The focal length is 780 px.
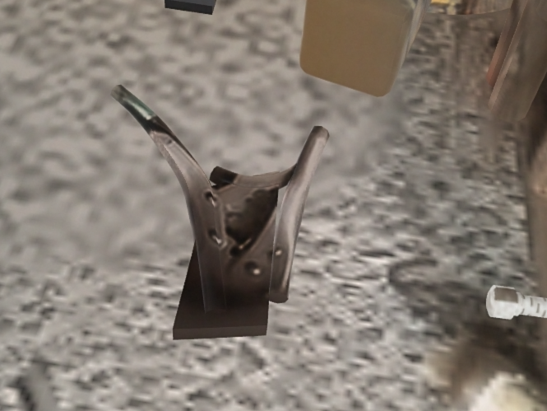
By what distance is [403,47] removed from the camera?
0.536m

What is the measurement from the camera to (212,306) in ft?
1.435

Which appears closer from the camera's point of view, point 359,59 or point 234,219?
point 234,219

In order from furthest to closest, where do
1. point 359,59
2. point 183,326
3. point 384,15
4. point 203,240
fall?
point 359,59 → point 384,15 → point 203,240 → point 183,326

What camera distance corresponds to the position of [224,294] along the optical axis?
1.463ft

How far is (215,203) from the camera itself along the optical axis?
1.586 feet

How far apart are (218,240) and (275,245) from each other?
0.114ft

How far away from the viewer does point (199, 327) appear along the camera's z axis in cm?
43.4

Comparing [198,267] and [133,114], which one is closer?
[198,267]

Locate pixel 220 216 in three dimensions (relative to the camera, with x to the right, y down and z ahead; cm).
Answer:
(-3.3, 0.7, 47.8)

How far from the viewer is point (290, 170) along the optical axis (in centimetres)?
50.2

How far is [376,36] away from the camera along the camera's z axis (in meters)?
0.519

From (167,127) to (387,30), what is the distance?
15.9 centimetres

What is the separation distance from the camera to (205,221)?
470mm

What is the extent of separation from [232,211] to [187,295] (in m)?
0.064

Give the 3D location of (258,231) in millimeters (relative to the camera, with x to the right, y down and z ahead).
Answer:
(-9, 16, 475)

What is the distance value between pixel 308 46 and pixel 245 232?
0.155 m
